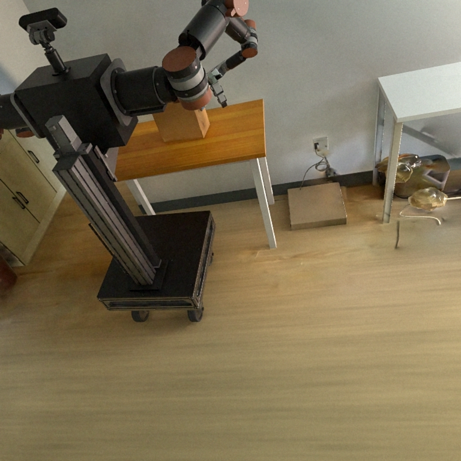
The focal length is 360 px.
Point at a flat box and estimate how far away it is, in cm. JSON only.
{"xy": [315, 214], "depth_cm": 226.2}
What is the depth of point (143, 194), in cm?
251.6
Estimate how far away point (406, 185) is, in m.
2.19
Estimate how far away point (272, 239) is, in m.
2.17
